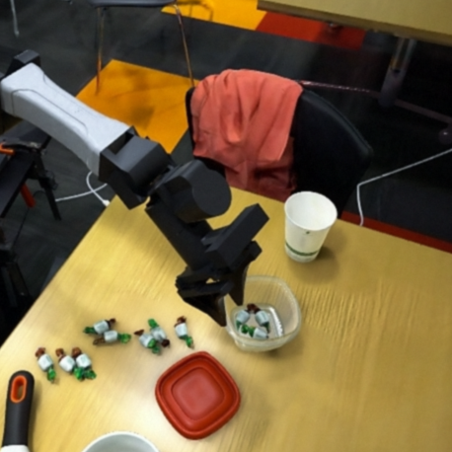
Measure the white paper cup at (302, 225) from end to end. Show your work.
True size ≈ 12.7 cm
Opposite edges: (287, 254), (319, 194)
Size in pixels = sqrt((319 - 287)^2 + (254 - 194)^2) = 68 px
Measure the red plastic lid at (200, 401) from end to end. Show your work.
True size ≈ 11.4 cm
Opposite edges: (173, 364), (220, 427)
Size in pixels = sqrt((220 - 173)^2 + (427 - 364)^2) = 79 px
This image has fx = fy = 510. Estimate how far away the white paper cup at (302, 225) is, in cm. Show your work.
Depth = focal length * true size / size in pixels = 510 * 12.7 / 68 = 95.2 cm
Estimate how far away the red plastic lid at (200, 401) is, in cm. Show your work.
Depth = focal length * true size / size in pixels = 510 * 11.4 / 79 = 73.6 cm
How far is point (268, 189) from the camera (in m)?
1.328
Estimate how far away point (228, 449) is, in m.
0.718
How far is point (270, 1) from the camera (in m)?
1.676
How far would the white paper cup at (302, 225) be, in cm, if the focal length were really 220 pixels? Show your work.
Depth = focal length * true size / size in pixels = 220 * 12.7 / 68 = 41.1 cm
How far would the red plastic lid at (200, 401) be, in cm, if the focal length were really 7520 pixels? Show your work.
Depth = focal length * true size / size in pixels = 7520 * 11.4 / 79 = 1085.2 cm
